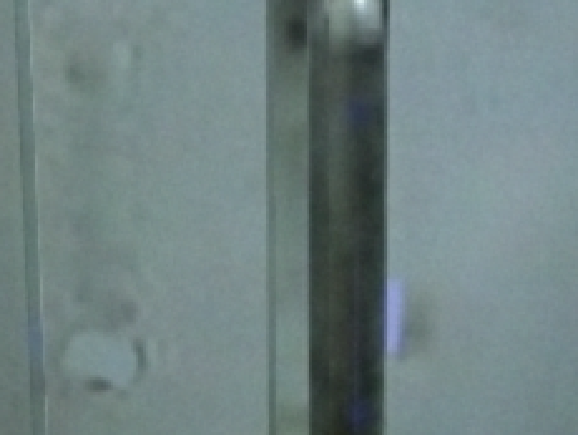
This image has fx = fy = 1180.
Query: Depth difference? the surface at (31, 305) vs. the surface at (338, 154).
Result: Just about 49 millimeters.
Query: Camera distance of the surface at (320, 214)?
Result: 300 millimeters from the camera.
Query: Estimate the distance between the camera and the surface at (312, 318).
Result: About 307 millimeters.
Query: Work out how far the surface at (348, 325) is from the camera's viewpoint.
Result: 302 millimeters, roughly.
